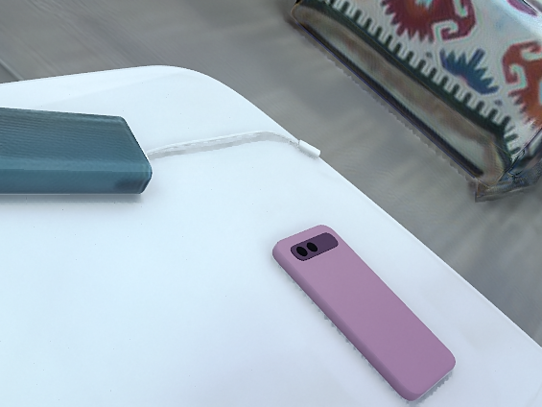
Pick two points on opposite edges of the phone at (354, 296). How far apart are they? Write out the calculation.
True size ≈ 15.9 cm
Opposite edges: (296, 233), (435, 384)
Size in pixels = √((435 − 296)² + (384 − 233)²) = 205 px
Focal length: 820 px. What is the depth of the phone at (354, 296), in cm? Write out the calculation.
Distance = focal length × true size / size in pixels = 820 × 15.9 / 205 = 63.6 cm
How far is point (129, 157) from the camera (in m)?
0.585
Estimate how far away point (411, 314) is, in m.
0.656
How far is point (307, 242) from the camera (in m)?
0.653
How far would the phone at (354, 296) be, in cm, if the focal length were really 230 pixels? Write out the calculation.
Distance = focal length × true size / size in pixels = 230 × 15.9 / 205 = 17.8 cm
